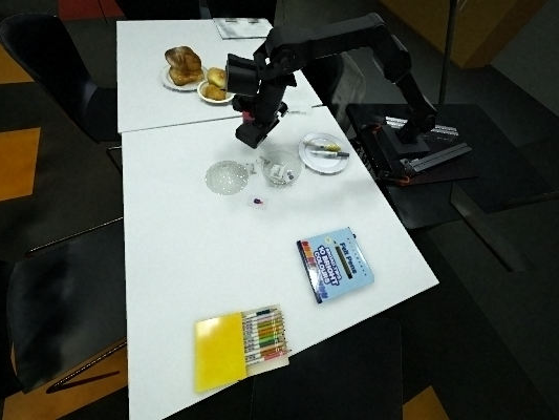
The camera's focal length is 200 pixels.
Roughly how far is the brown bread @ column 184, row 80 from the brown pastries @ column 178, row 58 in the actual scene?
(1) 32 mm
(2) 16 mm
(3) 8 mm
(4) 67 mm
4

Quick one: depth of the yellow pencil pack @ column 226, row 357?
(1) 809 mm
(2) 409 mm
2

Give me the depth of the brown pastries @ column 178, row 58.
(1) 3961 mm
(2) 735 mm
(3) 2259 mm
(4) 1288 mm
2

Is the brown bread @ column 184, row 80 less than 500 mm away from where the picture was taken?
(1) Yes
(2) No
2

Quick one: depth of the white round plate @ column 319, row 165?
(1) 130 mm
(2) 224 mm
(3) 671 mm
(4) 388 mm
3

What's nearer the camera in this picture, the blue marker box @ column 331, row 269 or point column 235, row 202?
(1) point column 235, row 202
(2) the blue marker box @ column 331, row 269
2

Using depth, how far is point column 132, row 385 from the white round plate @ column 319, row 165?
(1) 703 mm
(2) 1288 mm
1

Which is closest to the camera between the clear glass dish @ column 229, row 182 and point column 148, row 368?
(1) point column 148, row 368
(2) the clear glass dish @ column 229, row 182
1

